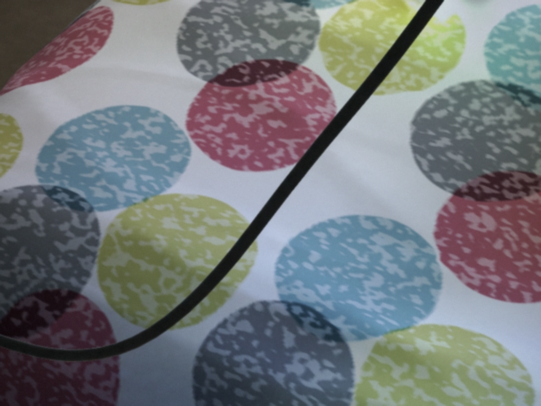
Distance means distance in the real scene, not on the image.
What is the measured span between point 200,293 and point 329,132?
85 millimetres

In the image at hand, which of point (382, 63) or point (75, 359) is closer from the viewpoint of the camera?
point (382, 63)

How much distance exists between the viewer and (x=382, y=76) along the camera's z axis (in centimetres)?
60.7

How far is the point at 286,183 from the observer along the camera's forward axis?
0.646 metres

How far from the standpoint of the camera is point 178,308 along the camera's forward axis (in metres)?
0.689

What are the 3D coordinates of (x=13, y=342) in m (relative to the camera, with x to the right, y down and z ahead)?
(-0.094, 0.051, 0.749)

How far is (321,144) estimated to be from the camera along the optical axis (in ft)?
2.072

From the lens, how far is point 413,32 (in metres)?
0.594

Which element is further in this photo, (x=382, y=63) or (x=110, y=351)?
(x=110, y=351)

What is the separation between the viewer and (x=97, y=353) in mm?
722

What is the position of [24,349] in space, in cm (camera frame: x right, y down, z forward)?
(-8.9, 5.3, 74.6)

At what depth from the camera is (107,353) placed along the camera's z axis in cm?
71.8

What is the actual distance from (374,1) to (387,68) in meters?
1.193

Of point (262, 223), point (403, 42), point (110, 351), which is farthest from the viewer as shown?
point (110, 351)

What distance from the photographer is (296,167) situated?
642 mm

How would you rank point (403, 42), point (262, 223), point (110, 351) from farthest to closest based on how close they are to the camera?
point (110, 351), point (262, 223), point (403, 42)

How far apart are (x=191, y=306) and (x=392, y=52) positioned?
132mm

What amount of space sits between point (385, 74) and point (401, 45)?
12 millimetres

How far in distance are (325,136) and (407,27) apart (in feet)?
0.170

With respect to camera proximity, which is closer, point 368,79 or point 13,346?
point 368,79

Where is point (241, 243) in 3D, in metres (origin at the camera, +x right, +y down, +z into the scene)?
(-0.009, 0.013, 0.665)

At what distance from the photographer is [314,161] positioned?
638 mm

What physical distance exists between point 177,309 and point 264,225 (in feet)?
0.169
